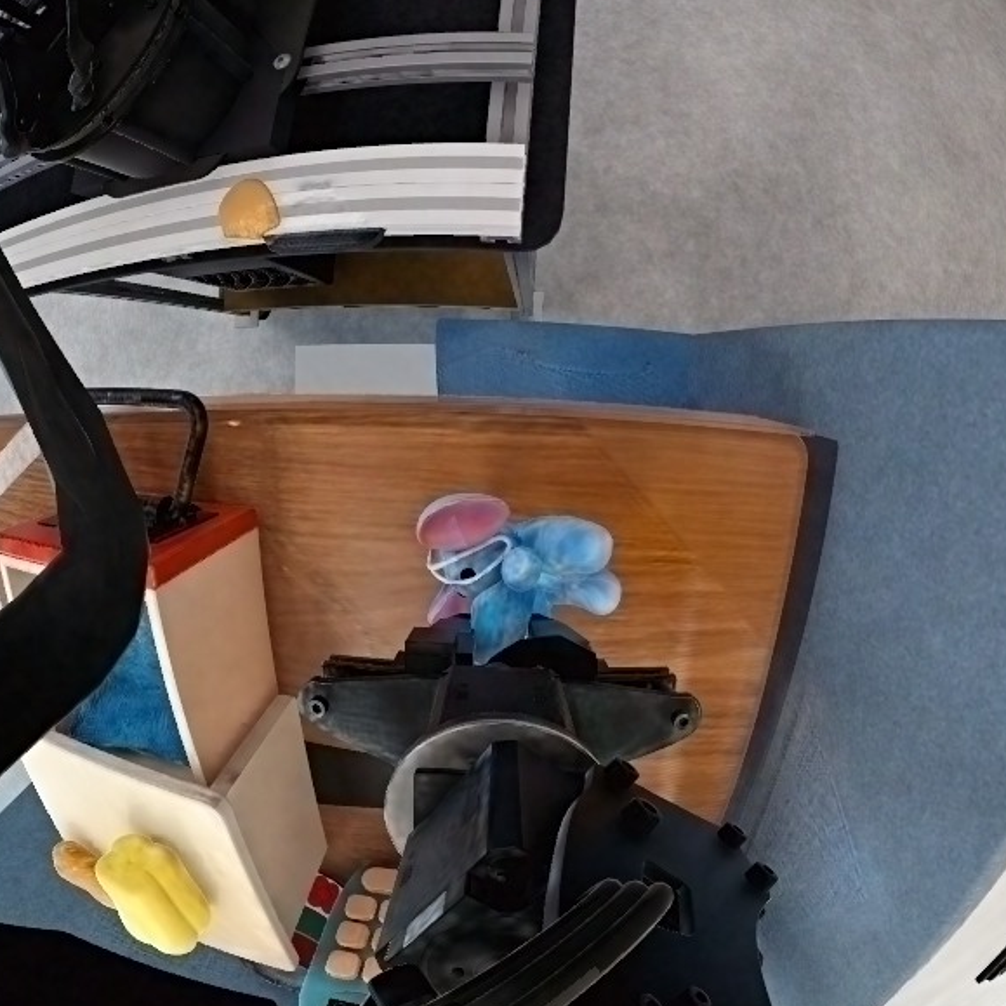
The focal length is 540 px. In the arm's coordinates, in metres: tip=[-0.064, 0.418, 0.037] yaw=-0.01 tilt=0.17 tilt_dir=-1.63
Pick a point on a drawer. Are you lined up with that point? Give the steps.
Drawer: at (230, 680)
Where the gripper would land: (510, 572)
Error right in the image: about -0.129 m
Error up in the image: about -0.040 m
Image right, in the arm's axes = (cos(yaw), sin(yaw)) = (cos(-0.01), sin(-0.01)) = (1.000, -0.010)
Image up, in the arm's axes = (-sin(yaw), cos(yaw)) = (0.010, 1.000)
Move = error right * image right + error up * image up = -0.129 * (1.000, -0.010) + (-0.040) * (0.010, 1.000) = (-0.129, -0.039) m
New position = tip + move = (-0.064, 0.418) + (-0.129, -0.039) = (-0.193, 0.379) m
Distance to move = sqrt((-0.129)^2 + (-0.039)^2) = 0.135 m
Lined up (within 0.02 m)? 0.135 >= 0.02, so no
